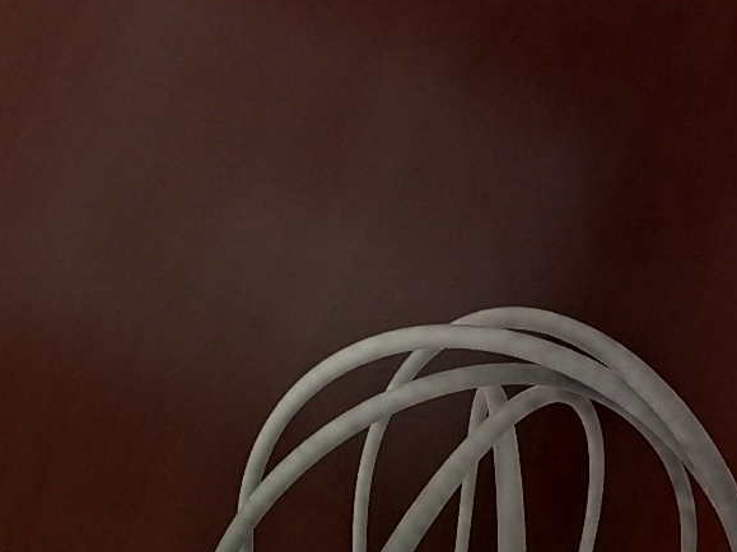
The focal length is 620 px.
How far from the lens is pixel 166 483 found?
95 millimetres

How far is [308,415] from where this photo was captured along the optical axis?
95mm

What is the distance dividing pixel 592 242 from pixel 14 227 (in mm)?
97

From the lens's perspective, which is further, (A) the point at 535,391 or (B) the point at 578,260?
(B) the point at 578,260

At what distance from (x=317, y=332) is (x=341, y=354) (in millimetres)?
48

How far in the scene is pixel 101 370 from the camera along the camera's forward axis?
9.5cm

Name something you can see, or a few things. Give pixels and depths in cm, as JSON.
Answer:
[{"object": "white whisk", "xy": [634, 396], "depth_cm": 3.6}]

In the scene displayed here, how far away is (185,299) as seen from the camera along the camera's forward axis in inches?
3.75

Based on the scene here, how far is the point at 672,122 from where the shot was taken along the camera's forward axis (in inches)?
3.69

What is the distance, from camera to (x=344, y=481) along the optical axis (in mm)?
95

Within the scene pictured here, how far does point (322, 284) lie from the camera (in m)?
0.10

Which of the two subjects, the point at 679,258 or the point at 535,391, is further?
the point at 679,258

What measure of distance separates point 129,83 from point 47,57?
0.02 meters

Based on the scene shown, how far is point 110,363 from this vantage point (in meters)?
0.10

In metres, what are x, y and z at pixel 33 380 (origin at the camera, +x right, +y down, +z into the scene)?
(-0.058, 0.017, 0.096)

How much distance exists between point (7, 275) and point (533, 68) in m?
0.10

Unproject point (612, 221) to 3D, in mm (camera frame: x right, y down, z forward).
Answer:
(39, -9, 94)
